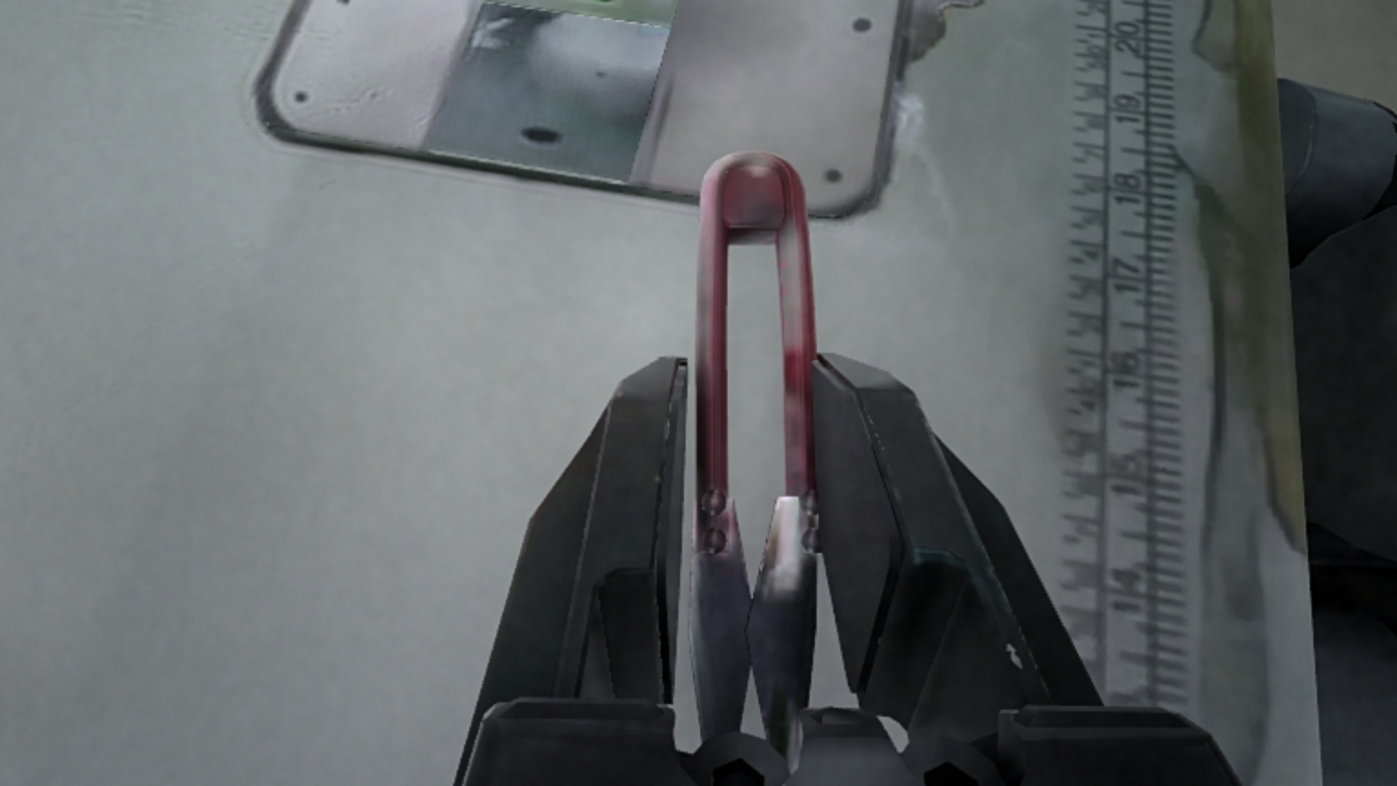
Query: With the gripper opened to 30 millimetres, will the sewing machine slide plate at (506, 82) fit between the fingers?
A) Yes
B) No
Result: B
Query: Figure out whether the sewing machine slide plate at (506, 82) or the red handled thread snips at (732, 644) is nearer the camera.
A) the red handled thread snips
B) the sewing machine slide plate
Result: A
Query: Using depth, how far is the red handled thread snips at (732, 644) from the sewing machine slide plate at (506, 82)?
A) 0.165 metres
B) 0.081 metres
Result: A
